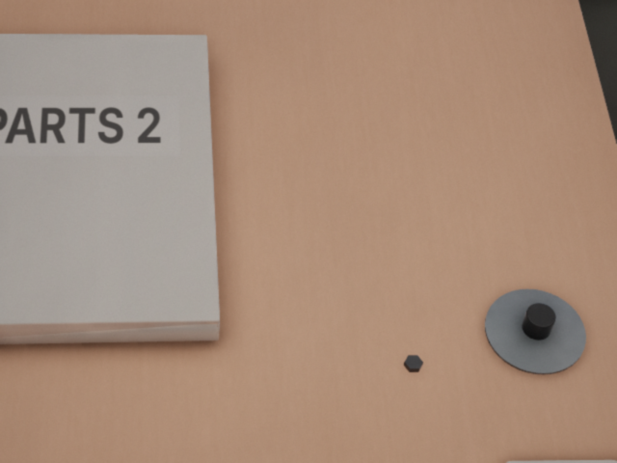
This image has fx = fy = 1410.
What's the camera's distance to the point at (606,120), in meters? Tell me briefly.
Roughly 1.197 m.

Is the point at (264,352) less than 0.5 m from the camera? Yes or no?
No

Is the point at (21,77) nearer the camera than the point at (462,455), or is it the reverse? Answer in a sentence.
The point at (462,455) is nearer.

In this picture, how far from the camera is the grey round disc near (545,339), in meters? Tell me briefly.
Close to 1.043 m.

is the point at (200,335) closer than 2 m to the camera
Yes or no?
Yes

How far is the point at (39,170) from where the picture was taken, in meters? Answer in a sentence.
That's 1.073 m.

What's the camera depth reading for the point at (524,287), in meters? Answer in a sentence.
It's about 1.078 m away.

